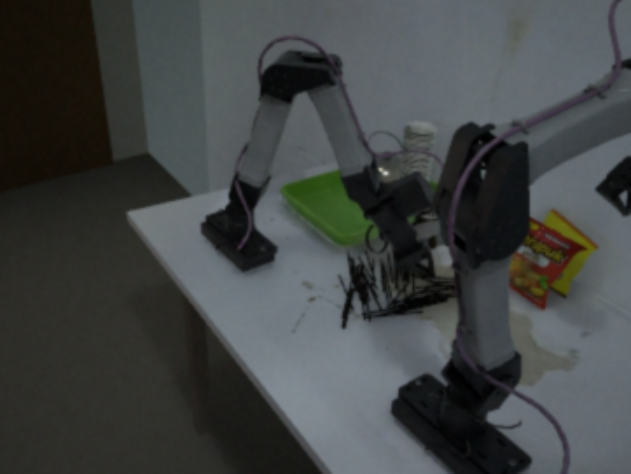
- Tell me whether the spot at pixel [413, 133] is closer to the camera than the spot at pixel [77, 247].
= yes
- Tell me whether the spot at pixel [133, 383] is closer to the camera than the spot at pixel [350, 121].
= no
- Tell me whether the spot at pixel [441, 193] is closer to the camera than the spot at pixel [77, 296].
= yes
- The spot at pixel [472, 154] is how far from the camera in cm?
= 69
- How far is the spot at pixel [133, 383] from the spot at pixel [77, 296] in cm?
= 55
